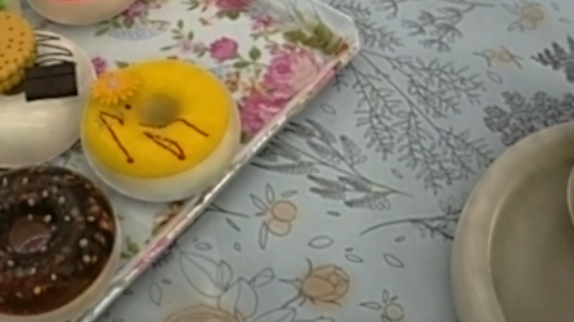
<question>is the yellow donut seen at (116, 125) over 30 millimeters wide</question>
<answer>yes</answer>
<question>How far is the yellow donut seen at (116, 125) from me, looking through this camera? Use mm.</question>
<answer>About 302 millimeters.</answer>
